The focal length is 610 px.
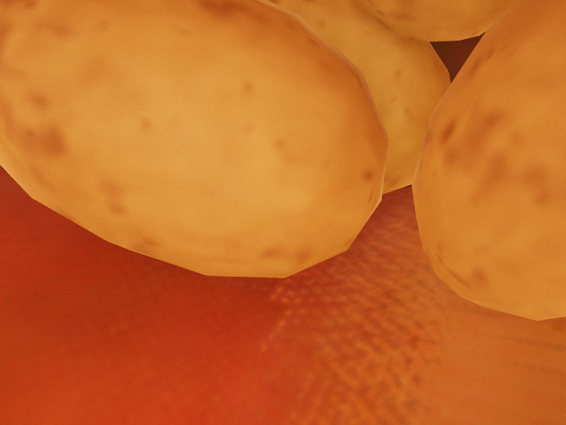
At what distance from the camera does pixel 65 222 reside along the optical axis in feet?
0.413

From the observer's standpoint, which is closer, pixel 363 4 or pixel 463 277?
pixel 463 277

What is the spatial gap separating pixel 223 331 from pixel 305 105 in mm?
45

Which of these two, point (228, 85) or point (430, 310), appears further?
point (430, 310)

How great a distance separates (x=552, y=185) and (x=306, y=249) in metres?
0.037

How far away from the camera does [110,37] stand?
0.273 ft

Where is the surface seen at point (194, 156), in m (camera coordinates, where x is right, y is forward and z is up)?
(-0.012, 0.082, 0.008)

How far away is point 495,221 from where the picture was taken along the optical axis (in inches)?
2.97

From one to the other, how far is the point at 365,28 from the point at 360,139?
0.033m

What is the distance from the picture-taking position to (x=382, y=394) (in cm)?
9.2

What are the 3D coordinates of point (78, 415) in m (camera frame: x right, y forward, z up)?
(-0.028, 0.084, -0.028)

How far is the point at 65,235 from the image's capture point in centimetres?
12.2

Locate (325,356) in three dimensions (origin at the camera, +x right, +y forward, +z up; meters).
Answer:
(0.007, 0.102, -0.024)

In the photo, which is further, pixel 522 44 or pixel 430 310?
pixel 430 310

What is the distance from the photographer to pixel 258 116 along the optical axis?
8.2 cm

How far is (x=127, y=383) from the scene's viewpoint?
0.092m

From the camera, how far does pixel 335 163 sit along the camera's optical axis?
0.087 meters

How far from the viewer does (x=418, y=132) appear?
116mm

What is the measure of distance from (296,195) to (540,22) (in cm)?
3.7

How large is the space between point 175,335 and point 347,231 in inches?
1.39
